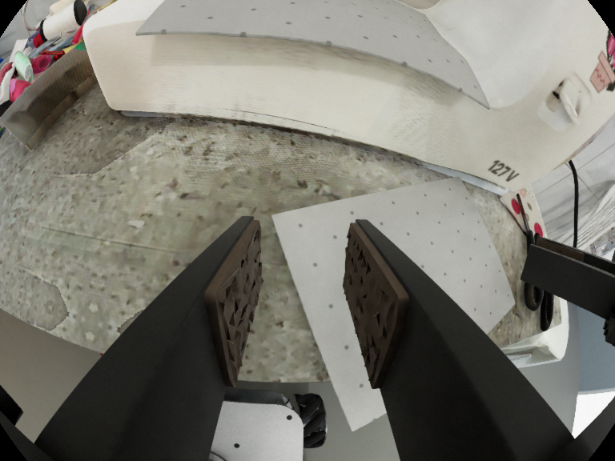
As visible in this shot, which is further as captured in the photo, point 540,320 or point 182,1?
point 540,320

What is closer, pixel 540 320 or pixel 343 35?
pixel 343 35

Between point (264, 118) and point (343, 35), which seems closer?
point (343, 35)

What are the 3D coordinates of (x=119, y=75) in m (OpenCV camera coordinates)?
(-0.111, -0.092, 0.098)

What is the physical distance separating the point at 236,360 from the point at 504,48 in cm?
20.4

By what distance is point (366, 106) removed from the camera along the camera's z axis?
0.410ft

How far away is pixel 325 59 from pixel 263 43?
3.0 cm

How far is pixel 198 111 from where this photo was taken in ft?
0.436

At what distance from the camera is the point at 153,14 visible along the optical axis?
6.2 cm

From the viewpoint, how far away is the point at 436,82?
0.335 ft

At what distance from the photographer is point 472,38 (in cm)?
11.4

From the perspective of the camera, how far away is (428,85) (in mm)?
105

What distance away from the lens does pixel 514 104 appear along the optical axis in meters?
0.108

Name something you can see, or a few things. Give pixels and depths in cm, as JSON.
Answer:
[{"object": "black cord", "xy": [576, 223], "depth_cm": 15.8}]

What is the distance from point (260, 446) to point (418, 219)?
1.881 ft

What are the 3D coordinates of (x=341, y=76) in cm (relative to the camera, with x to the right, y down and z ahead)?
(1.7, -7.7, 10.8)

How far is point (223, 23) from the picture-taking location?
6.9cm
